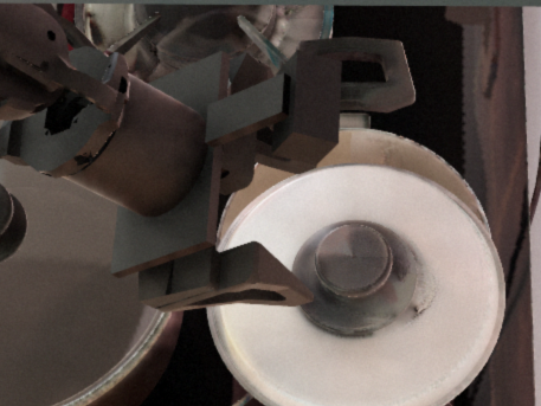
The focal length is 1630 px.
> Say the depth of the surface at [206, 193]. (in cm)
I'd say 75.7 centimeters.
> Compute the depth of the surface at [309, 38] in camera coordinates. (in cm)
119.0 centimeters from the camera.
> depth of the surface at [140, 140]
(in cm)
I'd estimate 74.0 centimeters.
